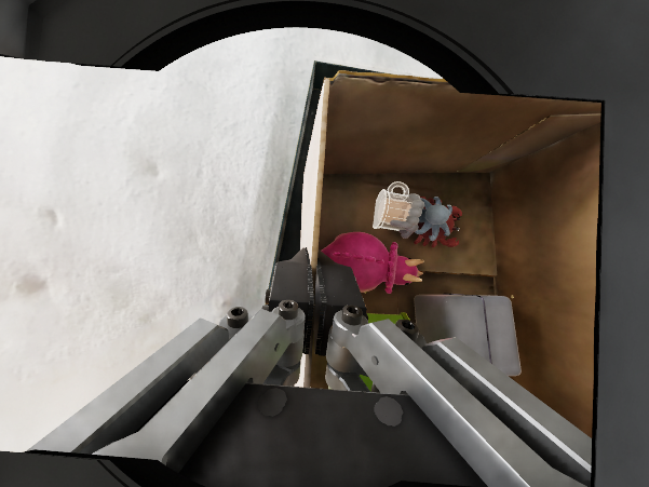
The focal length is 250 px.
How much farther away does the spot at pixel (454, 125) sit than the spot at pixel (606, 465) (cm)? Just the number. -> 14
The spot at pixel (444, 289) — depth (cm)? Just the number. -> 20
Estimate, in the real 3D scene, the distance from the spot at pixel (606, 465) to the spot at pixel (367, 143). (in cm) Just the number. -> 17
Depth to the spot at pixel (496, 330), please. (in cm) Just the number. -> 15
